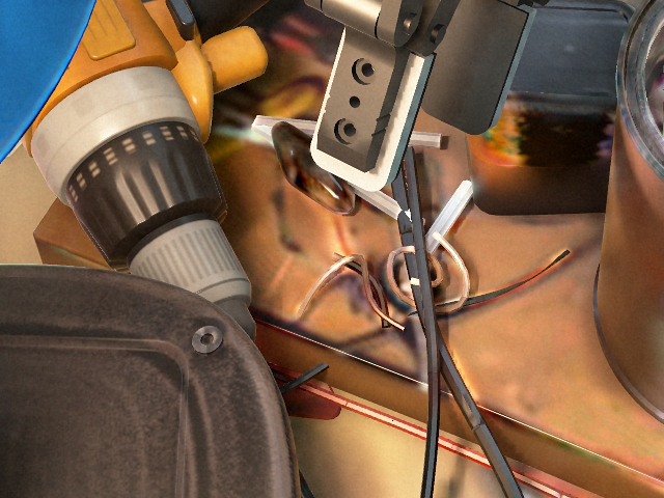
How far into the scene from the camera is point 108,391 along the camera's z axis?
0.54 m

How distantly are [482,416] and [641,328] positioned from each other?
0.199ft

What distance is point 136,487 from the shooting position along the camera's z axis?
52.2 centimetres

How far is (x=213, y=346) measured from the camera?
53.9 cm

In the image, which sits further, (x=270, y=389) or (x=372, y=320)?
(x=372, y=320)

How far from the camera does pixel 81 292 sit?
56.2cm

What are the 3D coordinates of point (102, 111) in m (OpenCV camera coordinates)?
(-0.070, -0.042, 0.570)

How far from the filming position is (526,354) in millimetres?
594

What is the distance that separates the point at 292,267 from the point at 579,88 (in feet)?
0.37

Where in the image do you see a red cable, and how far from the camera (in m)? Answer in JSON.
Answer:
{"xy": [346, 402], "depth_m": 0.614}

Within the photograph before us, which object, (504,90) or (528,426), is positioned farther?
(528,426)

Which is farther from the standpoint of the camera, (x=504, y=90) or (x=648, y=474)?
(x=648, y=474)

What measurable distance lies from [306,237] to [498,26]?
5.91 inches

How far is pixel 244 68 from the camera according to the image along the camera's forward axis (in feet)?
1.99

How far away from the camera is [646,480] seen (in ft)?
1.87

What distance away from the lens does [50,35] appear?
0.27 m

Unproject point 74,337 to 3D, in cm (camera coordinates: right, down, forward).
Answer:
(-7.6, 2.6, 55.3)

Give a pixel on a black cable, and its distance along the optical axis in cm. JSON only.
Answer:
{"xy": [415, 198], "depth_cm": 61.5}

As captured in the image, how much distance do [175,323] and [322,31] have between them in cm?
16.5
